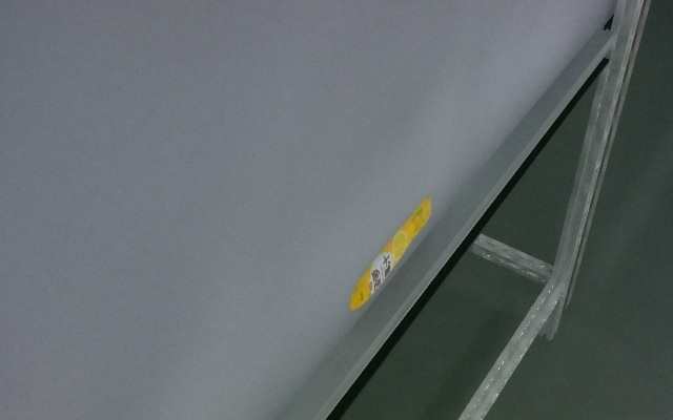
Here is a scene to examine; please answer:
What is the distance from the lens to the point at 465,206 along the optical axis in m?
1.210

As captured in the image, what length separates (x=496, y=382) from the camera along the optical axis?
1.718 metres

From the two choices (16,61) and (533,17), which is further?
(533,17)

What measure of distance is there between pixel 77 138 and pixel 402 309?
0.608m

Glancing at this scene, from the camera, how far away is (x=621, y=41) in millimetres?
1483

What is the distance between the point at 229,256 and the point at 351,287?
278 mm

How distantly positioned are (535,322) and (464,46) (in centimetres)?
88.9

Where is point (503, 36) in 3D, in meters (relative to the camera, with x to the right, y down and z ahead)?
(0.185, -0.193, 1.123)

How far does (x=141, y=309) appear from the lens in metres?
0.691

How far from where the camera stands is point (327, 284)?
968mm

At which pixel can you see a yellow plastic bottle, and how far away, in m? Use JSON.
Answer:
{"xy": [387, 264], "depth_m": 1.074}

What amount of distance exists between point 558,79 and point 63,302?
3.055 ft

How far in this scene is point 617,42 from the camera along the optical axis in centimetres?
149.9

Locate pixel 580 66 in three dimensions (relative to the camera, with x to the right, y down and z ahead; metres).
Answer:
(0.339, -0.199, 1.401)

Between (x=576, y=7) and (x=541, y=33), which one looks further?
(x=576, y=7)

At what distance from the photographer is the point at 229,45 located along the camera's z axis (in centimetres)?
65.8

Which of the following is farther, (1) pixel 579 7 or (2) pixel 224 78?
(1) pixel 579 7

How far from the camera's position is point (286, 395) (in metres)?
0.992
